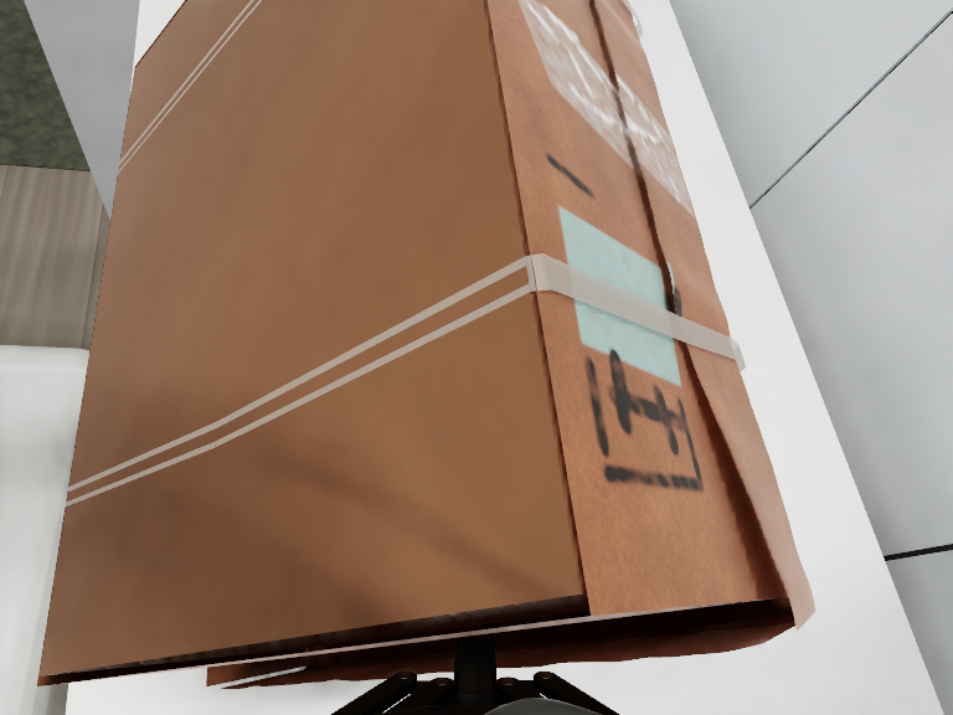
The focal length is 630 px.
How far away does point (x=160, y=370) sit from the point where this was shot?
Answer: 27.3 centimetres
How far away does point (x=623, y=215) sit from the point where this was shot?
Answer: 21.6 centimetres
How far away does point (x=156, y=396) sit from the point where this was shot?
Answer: 26.8 centimetres
